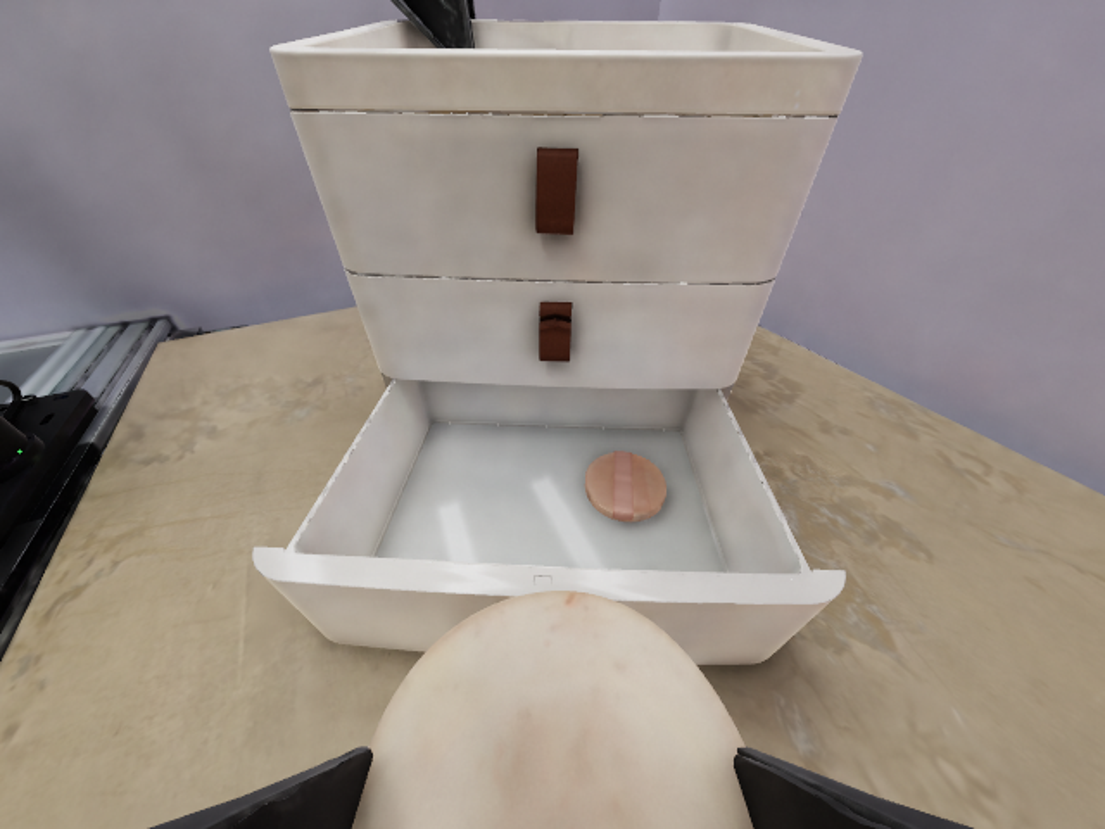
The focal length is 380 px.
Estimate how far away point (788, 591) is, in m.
0.161
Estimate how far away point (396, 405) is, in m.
0.277
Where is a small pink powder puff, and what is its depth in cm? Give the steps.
Location: (632, 498)
Edge pixels: (585, 486), (666, 486)
Span in pixels = 666 - 585 = 81 px
True span: about 5.9 cm
Distance from the camera = focal length * true span / span in pixels = 380 * 5.9 / 81 = 27.7 cm
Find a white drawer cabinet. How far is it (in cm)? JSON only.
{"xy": [511, 310], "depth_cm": 23.4}
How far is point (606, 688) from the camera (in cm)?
9.5
